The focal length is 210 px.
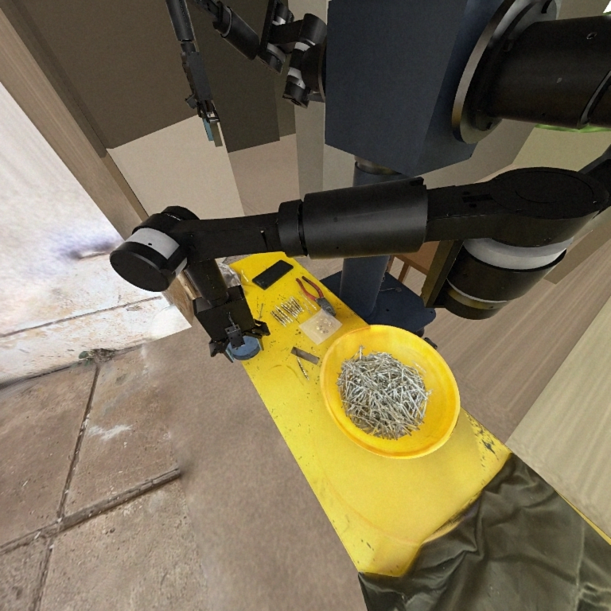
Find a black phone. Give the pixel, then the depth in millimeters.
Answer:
(281,267), 791 millimeters

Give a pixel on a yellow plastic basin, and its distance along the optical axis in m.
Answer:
(435, 430), 0.391 m

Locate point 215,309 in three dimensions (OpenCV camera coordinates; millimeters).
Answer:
(-163, 8, 390)

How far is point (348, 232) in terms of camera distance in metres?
0.19

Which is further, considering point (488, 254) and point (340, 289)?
point (340, 289)

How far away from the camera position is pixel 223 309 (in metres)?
0.40

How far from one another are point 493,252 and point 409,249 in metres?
0.07

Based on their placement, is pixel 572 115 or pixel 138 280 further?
pixel 572 115

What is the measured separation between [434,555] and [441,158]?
26.75 inches

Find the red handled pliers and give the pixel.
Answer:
(326,306)

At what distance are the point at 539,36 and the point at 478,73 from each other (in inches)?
2.36

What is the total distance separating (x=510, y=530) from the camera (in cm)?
33.8

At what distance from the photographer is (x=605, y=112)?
244 mm

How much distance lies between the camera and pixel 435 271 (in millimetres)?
253

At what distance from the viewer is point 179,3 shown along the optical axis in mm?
520

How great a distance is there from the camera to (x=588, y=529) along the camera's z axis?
34.1 cm

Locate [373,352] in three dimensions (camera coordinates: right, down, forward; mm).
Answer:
(175, 119, 550)

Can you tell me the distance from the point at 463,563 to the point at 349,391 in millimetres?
283

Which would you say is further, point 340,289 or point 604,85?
point 340,289

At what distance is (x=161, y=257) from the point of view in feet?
0.75
